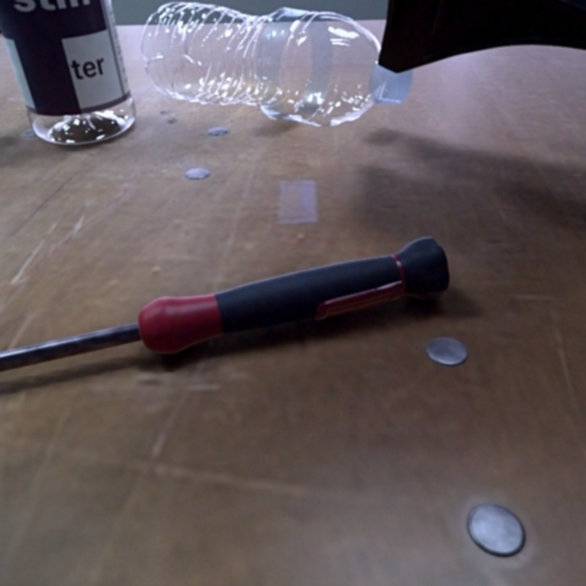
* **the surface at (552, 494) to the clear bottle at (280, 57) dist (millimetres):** 273
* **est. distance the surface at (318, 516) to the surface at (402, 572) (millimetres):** 24
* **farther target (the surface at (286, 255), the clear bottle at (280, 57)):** clear bottle at (280, 57)
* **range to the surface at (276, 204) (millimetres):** 271
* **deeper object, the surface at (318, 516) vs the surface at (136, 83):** surface at (136, 83)
